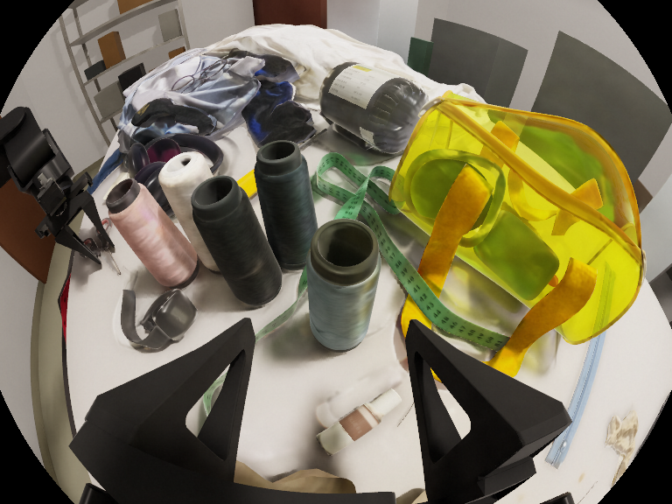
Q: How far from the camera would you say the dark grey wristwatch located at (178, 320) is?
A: ~189 millimeters
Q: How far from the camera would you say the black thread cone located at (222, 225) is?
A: ~135 millimeters
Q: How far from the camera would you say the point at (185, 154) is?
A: ~155 millimeters
